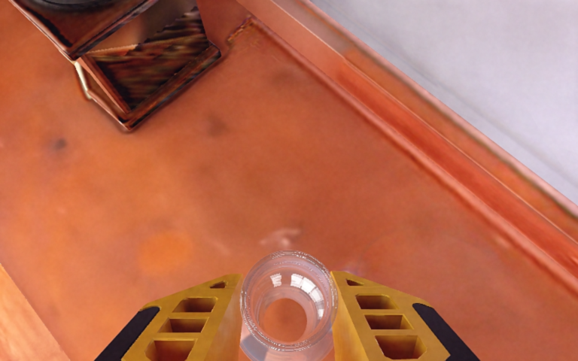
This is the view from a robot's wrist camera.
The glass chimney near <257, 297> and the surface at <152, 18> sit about seventeen centimetres from each other.
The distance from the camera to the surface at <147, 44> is twenty-three centimetres.
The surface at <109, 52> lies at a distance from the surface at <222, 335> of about eighteen centimetres.
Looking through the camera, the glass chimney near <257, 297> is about nineteen centimetres away.
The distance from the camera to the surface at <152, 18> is twenty-two centimetres.
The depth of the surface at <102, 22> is nineteen centimetres.
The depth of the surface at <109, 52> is twenty-one centimetres.
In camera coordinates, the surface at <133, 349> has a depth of nine centimetres.
